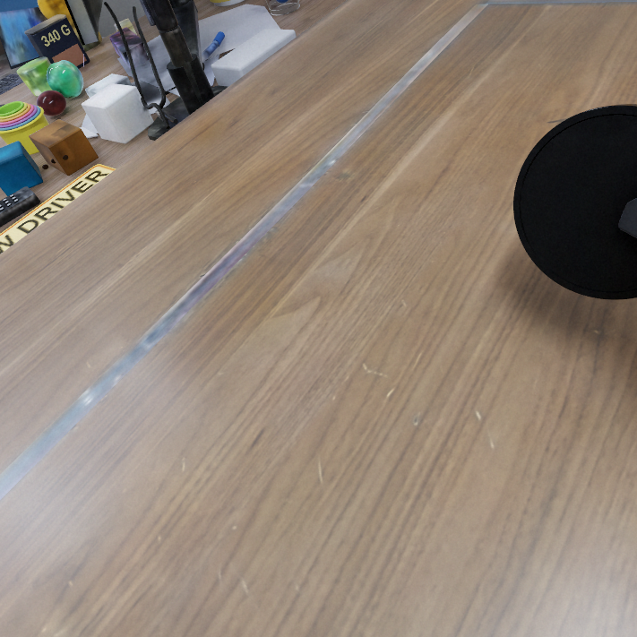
**Question:** Depth of pixel [417, 363] from the viewer (mm)? Just the number.
**Answer:** 322

**Question:** Depth of pixel [48, 50] from the viewer (mm)? Just the number.
**Answer:** 1004

**Question:** Depth of pixel [150, 581] from the viewer (mm)? Just the number.
**Answer:** 274

**Question:** Depth of pixel [367, 232] from the viewer (mm)? Just the number.
**Answer:** 413

**Question:** Depth of pixel [179, 409] from the viewer (mm)? Just the number.
**Answer:** 341

**Question:** Depth of pixel [427, 561] from the viewer (mm)? Just the number.
**Answer:** 251

**Question:** Find the real distance, not the image one, between pixel [137, 365] and pixel [367, 232]. (Unit: mm) Just the number.
**Answer:** 214

**Question:** Give me the range from the camera to pixel [137, 365]. (Unit: mm) Just the number.
**Answer:** 376

